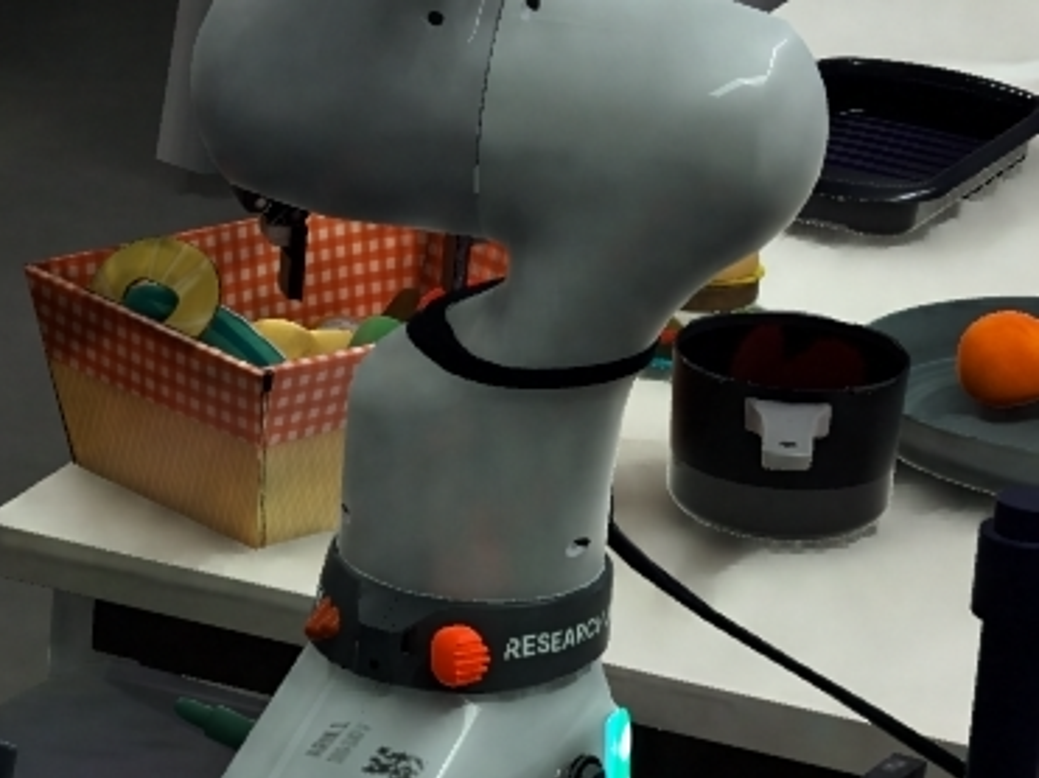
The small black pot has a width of 0.4 feet.
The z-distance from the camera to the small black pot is 10.2 feet.
